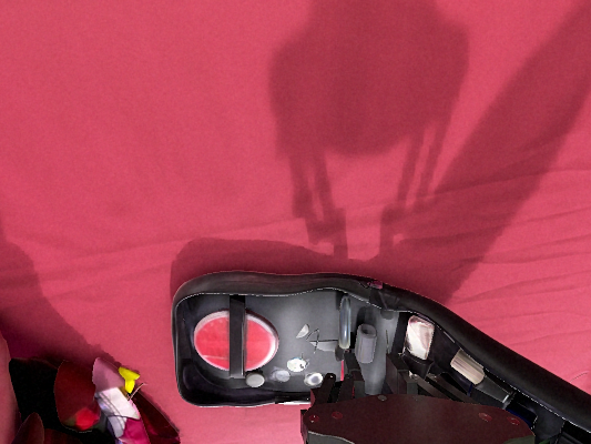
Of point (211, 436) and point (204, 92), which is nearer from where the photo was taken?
point (204, 92)

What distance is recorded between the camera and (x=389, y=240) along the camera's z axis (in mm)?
169

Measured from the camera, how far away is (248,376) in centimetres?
20.6

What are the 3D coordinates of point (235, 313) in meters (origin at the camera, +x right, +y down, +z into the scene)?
(-0.038, 0.059, 0.174)

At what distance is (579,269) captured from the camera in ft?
0.60

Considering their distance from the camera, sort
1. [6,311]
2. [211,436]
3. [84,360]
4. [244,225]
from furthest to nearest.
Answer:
[211,436], [84,360], [6,311], [244,225]

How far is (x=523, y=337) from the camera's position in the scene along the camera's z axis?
0.21 m

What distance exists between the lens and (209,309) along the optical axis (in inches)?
6.96

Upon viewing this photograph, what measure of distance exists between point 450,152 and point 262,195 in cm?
10.5

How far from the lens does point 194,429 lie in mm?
242

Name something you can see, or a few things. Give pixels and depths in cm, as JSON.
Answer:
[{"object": "multicolored fabric", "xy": [113, 392], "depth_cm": 20.3}, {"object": "small grey hollow cylinder", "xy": [366, 352], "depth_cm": 18.4}]

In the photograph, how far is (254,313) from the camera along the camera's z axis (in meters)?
0.18

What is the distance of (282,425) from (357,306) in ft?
0.49

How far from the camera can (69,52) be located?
123mm

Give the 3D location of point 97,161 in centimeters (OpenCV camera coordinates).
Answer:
(-10.5, -3.2, 14.3)

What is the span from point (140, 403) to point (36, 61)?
0.24 meters

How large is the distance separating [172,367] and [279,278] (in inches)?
4.87

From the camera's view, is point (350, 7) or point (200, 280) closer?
point (350, 7)
